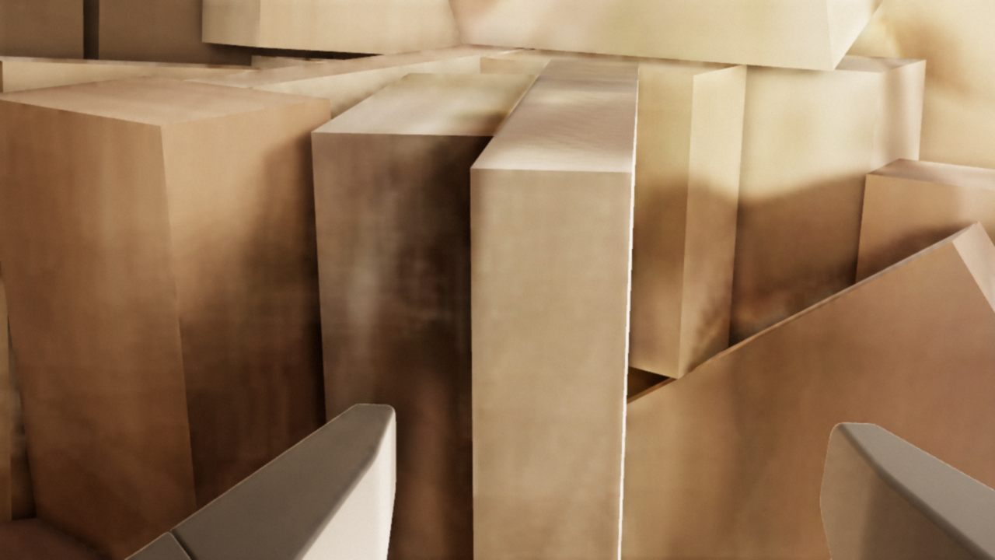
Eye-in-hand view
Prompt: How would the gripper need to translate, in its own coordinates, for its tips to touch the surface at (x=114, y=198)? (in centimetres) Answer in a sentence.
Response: The fingertips need to go 6.2 cm left, 1.7 cm up and 3.5 cm forward.

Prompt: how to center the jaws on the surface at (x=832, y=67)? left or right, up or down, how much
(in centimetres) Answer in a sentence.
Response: That's 4.4 cm right and 2.3 cm up.

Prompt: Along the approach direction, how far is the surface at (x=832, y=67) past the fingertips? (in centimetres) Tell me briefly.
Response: 9.3 cm in the pointing direction.

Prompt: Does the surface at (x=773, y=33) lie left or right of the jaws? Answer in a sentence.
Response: Pretty sure it's right.

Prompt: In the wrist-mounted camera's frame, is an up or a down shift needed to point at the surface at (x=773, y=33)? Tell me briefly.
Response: In the picture, up.

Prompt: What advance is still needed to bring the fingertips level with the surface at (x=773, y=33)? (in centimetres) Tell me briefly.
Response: About 9.8 cm, forward only.

